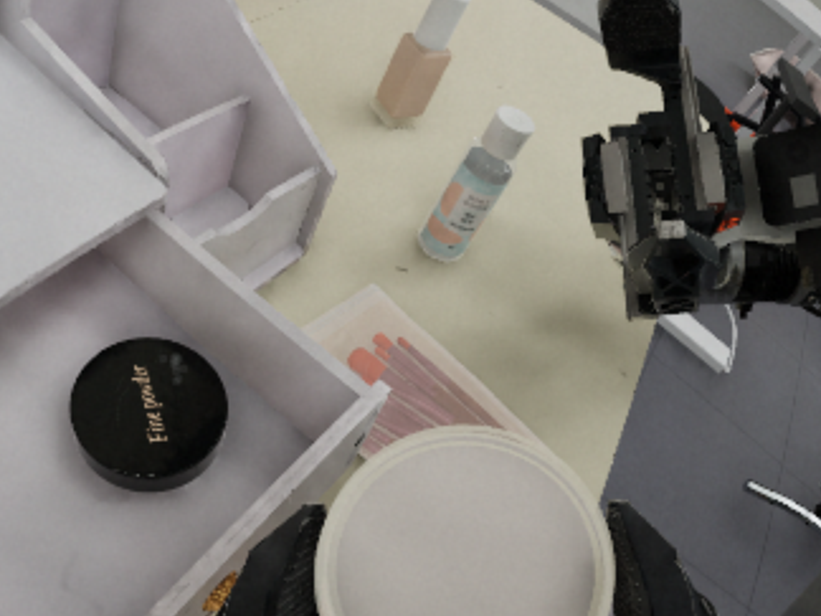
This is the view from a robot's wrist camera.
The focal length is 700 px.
<question>What's the spacing between the jaw tips and the bottle near [462, 198], in meters?</question>
<answer>0.281</answer>
